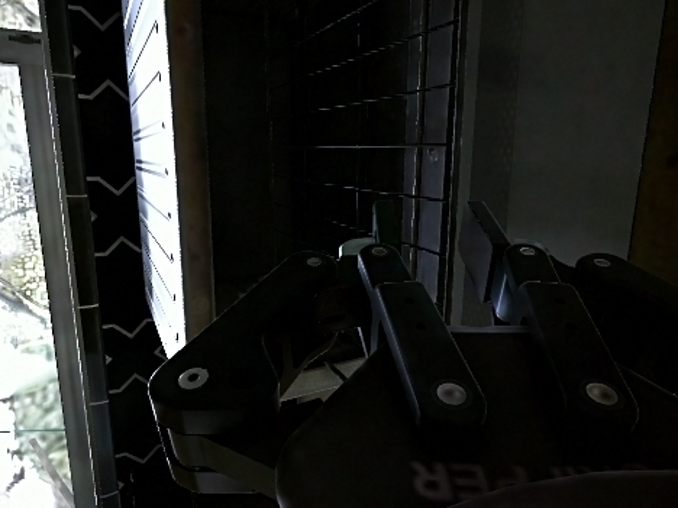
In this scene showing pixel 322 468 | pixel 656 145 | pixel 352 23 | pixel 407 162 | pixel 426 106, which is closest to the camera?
pixel 322 468

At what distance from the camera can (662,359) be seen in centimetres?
11.0

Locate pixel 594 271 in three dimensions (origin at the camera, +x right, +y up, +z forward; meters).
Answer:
(0.067, -0.005, 0.117)

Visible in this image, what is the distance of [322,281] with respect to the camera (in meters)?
0.117

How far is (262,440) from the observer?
0.083m

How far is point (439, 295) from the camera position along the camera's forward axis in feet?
1.132

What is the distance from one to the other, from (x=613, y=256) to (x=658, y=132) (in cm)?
11.6

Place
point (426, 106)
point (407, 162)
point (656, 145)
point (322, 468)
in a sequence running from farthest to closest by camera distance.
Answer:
point (407, 162) > point (426, 106) > point (656, 145) > point (322, 468)

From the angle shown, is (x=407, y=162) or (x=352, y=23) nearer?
(x=407, y=162)

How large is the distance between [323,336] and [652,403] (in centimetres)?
7.8

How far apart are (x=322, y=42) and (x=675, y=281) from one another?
41.2 cm

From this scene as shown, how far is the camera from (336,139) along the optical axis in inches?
18.82

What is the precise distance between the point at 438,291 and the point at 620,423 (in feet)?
0.904

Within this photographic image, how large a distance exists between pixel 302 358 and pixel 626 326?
8.9 cm

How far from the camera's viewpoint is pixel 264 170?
57.8 cm

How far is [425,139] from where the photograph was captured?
1.122 feet

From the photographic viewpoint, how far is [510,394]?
8.4 cm

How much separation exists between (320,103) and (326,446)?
47.4 centimetres

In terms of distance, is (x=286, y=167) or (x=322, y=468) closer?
(x=322, y=468)

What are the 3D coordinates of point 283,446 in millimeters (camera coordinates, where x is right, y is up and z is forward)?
(-10, -35, 82)

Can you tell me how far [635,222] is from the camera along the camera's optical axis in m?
0.212

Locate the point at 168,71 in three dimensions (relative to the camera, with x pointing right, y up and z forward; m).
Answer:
(-0.096, 0.103, 0.257)

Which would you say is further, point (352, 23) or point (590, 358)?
point (352, 23)
